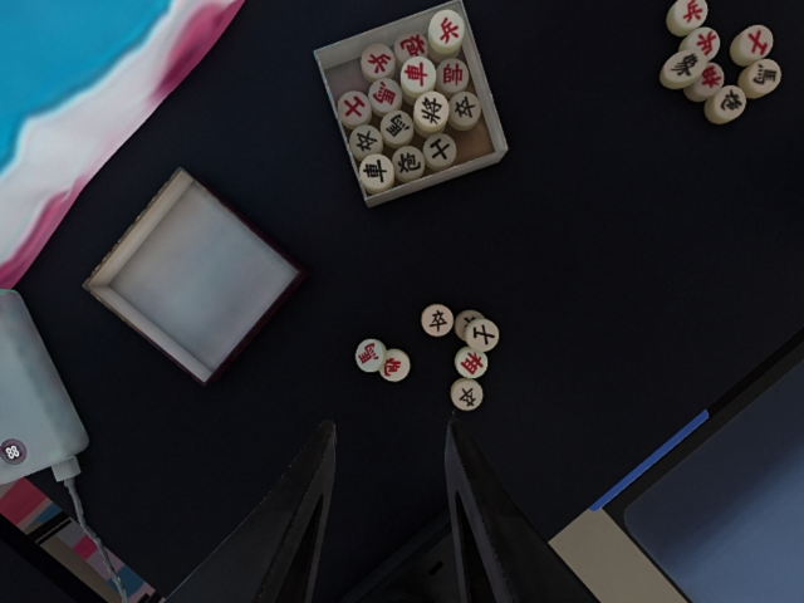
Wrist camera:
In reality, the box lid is 12.9 cm wide.
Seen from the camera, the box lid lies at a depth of 24.6 cm.
